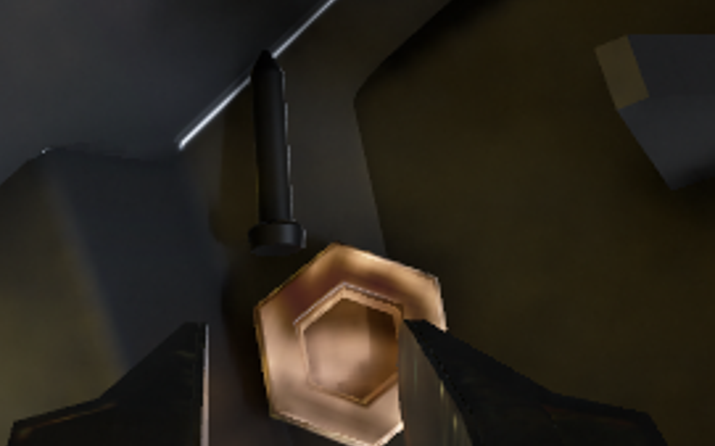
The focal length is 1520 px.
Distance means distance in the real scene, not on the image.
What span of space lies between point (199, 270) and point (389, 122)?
1.26 inches

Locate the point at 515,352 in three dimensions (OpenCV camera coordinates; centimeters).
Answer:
(2.0, 1.7, 19.6)

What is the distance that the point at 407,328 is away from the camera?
4.93 inches

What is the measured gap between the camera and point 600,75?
0.655ft

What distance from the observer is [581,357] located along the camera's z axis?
195 millimetres

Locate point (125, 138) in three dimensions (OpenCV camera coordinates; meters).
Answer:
(-0.029, -0.011, 0.191)

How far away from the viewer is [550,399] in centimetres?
10.1

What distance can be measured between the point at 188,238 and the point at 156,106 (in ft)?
0.06

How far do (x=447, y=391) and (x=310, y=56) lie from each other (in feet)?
0.35

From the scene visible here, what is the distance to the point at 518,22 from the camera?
20.2cm

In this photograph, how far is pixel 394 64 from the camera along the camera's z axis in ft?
0.67

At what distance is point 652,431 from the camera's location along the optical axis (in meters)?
0.10

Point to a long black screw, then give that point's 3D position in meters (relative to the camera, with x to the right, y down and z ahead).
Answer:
(267, 135), at (-0.012, -0.011, 0.197)

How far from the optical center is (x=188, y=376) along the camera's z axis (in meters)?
0.11
